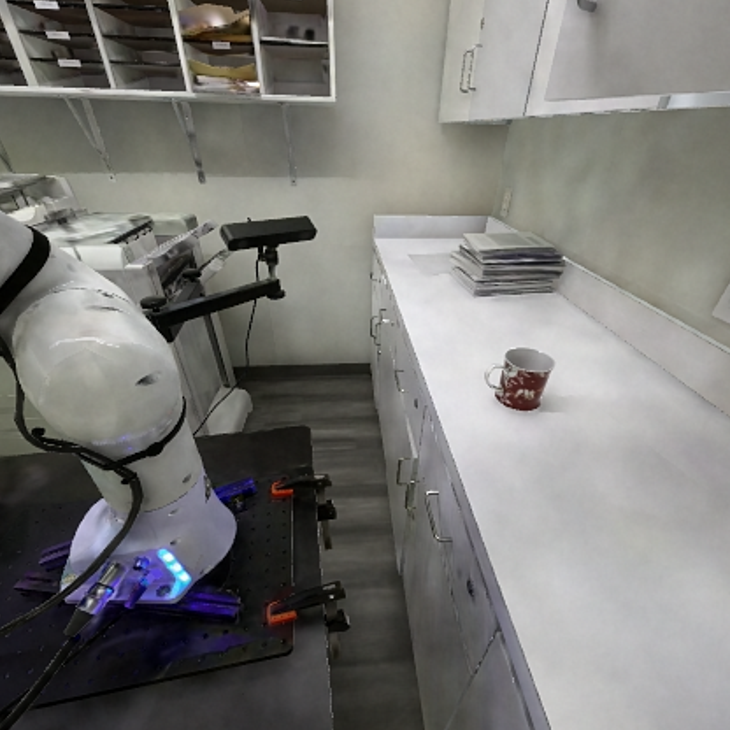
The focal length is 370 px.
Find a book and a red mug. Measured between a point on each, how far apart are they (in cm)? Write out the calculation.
Book: at (499, 239), depth ≈ 125.0 cm
Red mug: at (516, 379), depth ≈ 69.3 cm
Offset across the image ≈ 52.5 cm
Depth offset = 125.0 − 69.3 = 55.7 cm
Straight-line distance = √(offset across the image² + depth offset²) = √(52.5² + 55.7²) = 76.5 cm
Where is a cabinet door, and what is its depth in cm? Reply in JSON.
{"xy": [439, 634], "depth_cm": 73.1}
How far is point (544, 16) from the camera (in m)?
0.782
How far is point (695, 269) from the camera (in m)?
0.812
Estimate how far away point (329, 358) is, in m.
2.277
